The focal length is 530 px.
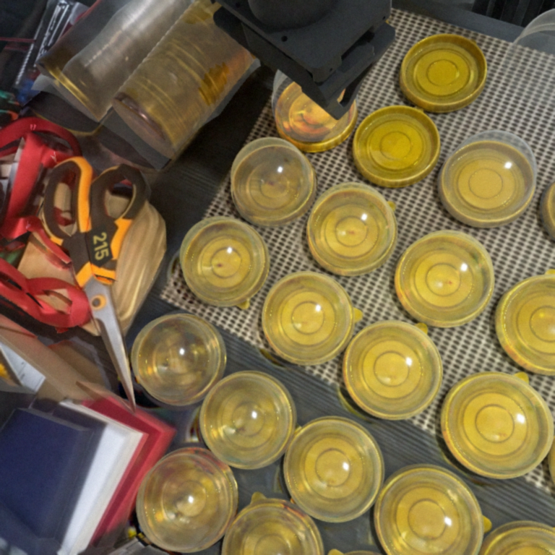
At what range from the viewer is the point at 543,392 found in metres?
0.362

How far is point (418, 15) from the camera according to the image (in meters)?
0.457

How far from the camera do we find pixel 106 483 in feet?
1.062

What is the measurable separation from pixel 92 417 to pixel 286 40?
259mm

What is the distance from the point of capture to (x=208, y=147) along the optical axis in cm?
45.7

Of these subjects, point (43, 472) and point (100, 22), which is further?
point (100, 22)

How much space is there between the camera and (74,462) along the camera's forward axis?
1.052 feet

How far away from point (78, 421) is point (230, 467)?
4.46 inches

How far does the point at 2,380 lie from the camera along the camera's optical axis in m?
0.336

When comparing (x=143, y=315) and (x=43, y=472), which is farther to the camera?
(x=143, y=315)

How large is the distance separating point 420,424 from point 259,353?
0.412 feet

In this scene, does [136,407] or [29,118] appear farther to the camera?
[29,118]

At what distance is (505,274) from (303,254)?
0.489 ft

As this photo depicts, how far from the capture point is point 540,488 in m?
0.348

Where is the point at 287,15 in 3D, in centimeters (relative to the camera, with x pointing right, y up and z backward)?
(0.6, 14.8, -30.2)

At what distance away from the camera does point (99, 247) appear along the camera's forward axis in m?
0.407

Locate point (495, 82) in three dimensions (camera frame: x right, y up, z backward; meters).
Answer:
(0.175, 0.156, -0.428)
